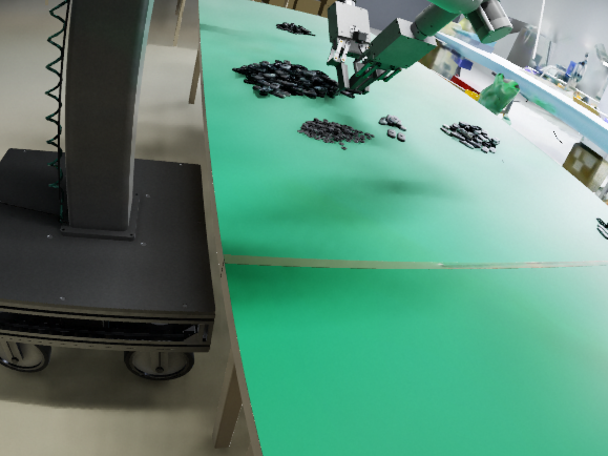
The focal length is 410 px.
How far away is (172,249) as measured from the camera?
0.883 m

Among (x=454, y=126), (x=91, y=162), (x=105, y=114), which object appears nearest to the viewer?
(x=105, y=114)

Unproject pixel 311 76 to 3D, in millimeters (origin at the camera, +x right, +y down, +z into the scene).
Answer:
(16, -370, 958)

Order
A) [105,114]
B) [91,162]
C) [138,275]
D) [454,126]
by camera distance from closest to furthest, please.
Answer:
[105,114] → [91,162] → [138,275] → [454,126]

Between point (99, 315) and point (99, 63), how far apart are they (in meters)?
0.468

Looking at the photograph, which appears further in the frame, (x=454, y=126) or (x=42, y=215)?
(x=454, y=126)

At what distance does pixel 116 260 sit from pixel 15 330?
10.80 inches

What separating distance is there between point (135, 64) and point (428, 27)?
20.57 inches

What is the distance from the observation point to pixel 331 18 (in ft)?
2.802

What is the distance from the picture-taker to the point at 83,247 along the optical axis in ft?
2.631

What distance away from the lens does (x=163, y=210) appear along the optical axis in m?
0.980

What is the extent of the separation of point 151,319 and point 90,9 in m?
0.578

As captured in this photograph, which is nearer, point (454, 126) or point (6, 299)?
point (6, 299)

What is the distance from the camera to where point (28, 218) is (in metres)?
0.810

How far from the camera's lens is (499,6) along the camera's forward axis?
0.521 meters

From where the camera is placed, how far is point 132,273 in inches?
31.17

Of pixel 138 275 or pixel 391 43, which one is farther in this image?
pixel 138 275

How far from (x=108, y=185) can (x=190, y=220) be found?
24.5cm

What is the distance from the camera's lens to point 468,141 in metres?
1.012

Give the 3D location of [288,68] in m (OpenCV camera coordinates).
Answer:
(-0.041, -0.390, 0.958)

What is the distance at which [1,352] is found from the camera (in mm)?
839

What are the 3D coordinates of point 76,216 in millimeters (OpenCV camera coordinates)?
(-498, -18, 805)

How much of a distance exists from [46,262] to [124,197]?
0.219m
